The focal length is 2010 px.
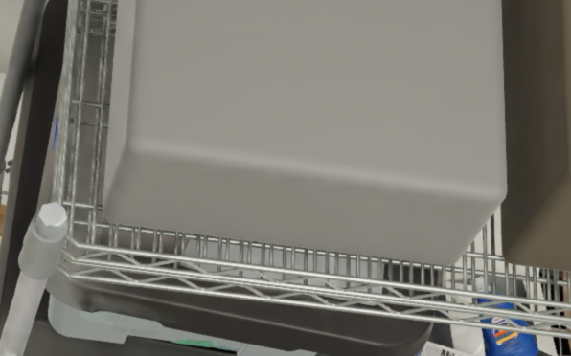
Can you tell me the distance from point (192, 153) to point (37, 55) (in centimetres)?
85.5

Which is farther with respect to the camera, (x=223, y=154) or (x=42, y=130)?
(x=42, y=130)

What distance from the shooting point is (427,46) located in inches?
69.24

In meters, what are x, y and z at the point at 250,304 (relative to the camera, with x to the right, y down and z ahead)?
(-0.036, 0.132, 2.081)

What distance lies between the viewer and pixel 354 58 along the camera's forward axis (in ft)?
5.692

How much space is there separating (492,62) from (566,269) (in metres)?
0.216

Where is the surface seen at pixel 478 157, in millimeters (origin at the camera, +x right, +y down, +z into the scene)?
(165, -18, 1719)

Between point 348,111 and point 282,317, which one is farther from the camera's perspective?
point 282,317

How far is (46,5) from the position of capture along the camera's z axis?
2.506 m

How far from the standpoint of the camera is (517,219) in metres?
1.812

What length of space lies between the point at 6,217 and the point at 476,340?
64.0 cm

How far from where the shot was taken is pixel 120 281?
71.60 inches

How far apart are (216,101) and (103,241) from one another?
0.432 metres

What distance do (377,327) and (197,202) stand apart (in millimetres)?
438

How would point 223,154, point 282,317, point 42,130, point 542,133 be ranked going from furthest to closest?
point 42,130 > point 282,317 > point 542,133 > point 223,154

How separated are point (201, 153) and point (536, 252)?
348 mm

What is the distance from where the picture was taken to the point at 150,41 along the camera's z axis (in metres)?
1.694

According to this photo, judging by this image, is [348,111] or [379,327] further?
[379,327]

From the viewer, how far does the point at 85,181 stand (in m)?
2.094

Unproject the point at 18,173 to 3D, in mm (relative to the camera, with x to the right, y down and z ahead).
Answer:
(-320, -5, 2403)

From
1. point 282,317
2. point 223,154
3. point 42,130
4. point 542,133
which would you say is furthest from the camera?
point 42,130

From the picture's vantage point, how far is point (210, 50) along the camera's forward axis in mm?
1704

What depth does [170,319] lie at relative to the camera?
2.077 m
